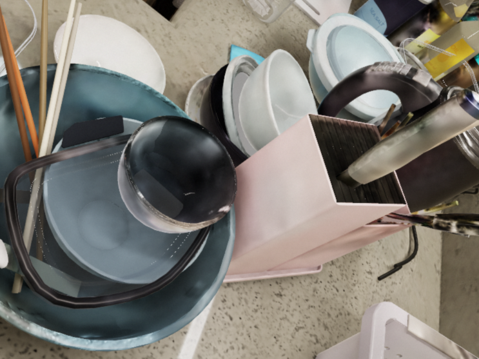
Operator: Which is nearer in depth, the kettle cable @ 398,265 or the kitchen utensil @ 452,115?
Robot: The kitchen utensil, I think.
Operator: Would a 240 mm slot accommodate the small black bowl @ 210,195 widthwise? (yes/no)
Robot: yes
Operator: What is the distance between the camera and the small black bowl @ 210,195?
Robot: About 490 mm from the camera.
